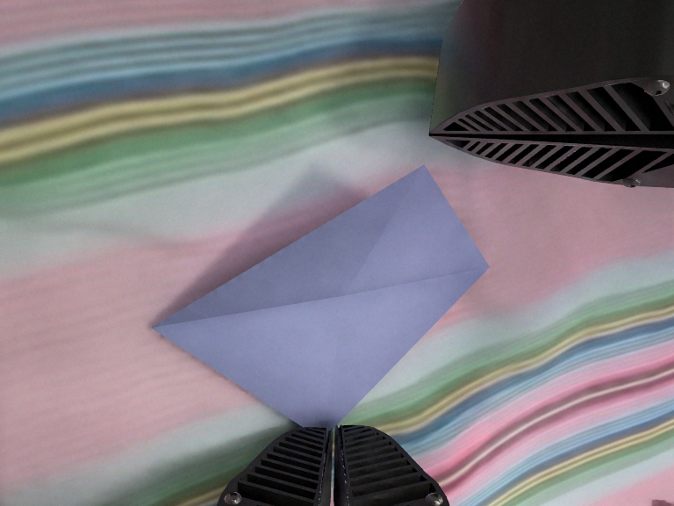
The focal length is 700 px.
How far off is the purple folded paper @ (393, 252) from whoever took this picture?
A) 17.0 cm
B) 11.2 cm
A)
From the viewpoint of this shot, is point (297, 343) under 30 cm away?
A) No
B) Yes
B)
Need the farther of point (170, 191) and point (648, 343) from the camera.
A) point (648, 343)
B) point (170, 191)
A)
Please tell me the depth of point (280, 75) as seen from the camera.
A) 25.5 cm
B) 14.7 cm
B)
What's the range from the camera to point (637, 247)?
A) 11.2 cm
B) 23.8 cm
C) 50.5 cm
B)
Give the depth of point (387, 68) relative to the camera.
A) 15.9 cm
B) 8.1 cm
A)
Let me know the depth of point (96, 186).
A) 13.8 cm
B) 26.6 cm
A)
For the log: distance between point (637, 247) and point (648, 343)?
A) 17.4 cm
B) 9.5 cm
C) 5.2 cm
C)
